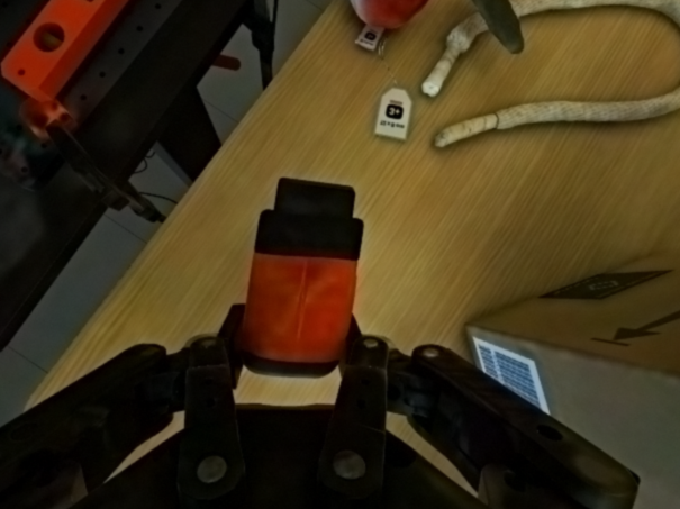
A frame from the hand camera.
How wide does the hand have to open to take the measuring tape at [299, 328]?
(A) 0.038m (B) 0.014m (C) 0.023m (D) 0.008m
(A)
Can u tell how long the measuring tape at [299, 328] is
(A) 0.218m (B) 0.127m (C) 0.073m (D) 0.043m
(C)
At what distance from the camera does the white rope at [526, 5] appear?
(A) 0.527m (B) 0.335m (C) 0.135m (D) 0.213m
(B)
